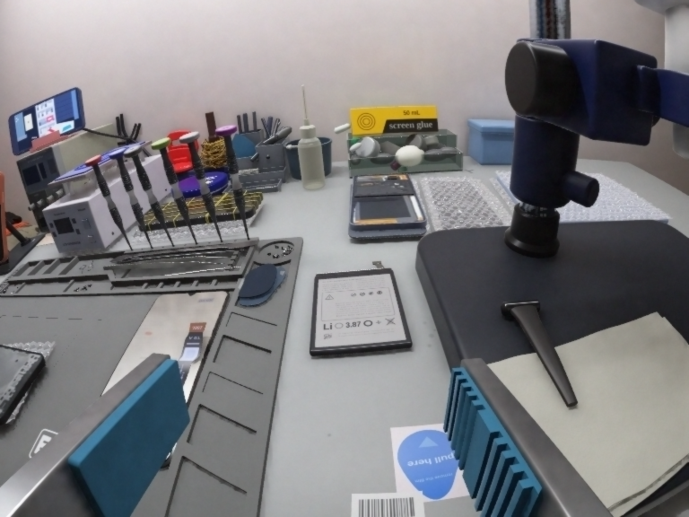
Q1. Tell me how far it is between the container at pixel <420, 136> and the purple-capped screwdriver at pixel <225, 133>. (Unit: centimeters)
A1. 32.4 cm

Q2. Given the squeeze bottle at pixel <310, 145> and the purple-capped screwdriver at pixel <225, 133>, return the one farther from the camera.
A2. the squeeze bottle

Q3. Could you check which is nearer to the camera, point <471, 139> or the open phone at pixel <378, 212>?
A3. the open phone at pixel <378, 212>

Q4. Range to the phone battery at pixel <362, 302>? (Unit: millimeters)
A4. 247 mm

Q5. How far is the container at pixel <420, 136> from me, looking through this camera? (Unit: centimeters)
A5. 49.8 cm

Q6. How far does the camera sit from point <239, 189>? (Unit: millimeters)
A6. 308 mm

